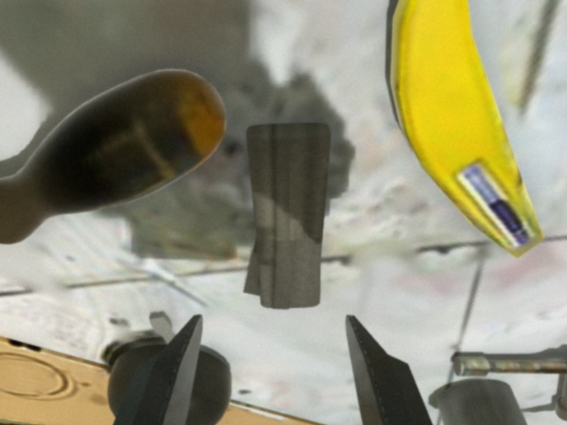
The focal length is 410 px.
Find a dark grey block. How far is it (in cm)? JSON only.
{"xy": [297, 207], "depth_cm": 16.8}
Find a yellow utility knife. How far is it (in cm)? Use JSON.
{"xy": [439, 131], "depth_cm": 14.3}
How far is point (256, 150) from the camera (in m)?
0.15
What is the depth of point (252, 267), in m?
0.21
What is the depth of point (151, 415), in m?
0.10
